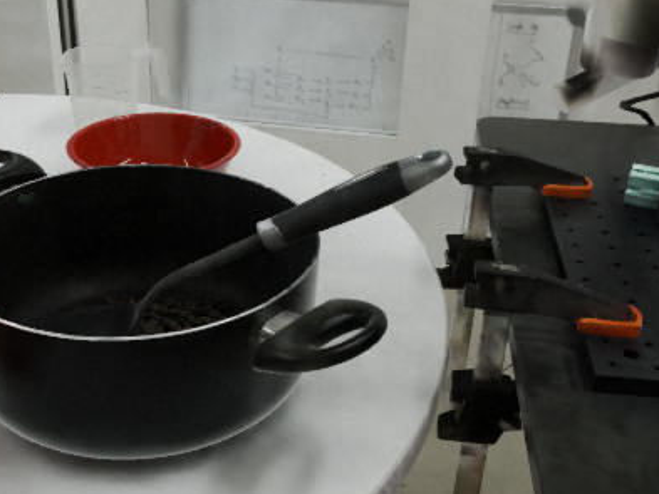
<question>In this picture, how far from the camera is the black cooking spoon at (409,180)?</question>
<answer>approximately 62.0 cm</answer>
<question>What's the camera's distance to the surface at (579,355)?</question>
<answer>approximately 61.2 cm</answer>
<question>At what distance from the camera does the clear plastic measuring cup at (96,72) appear?</question>
<answer>approximately 101.2 cm</answer>
<question>Answer this for the image: the surface at (238,320) closer to the camera than the surface at (518,215)? Yes or no?</question>
<answer>yes</answer>
<question>Depth reading at the surface at (284,228)?</question>
<answer>approximately 62.8 cm</answer>
